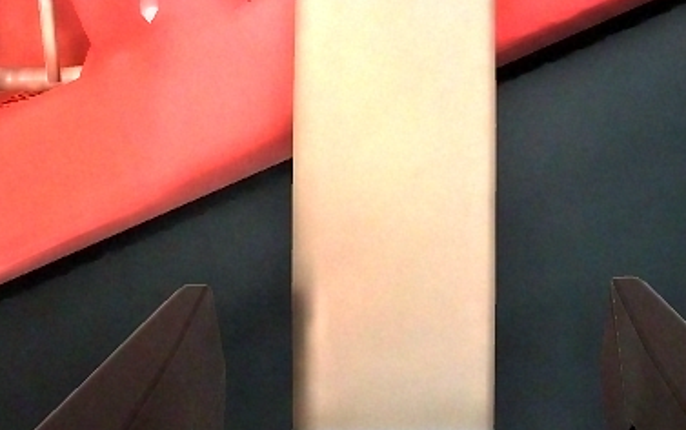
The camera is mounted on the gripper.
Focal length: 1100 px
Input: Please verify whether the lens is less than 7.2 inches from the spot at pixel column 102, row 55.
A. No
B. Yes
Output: B
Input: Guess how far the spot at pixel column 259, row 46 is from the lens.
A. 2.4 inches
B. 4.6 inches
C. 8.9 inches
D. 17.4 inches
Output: B
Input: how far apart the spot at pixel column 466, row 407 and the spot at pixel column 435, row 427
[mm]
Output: 4 millimetres
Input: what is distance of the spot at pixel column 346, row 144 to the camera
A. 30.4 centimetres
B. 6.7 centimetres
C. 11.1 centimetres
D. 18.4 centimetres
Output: C
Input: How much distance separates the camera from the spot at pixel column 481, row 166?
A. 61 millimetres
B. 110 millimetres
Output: B
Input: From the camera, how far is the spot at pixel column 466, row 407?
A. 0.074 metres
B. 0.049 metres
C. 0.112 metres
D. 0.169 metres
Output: C
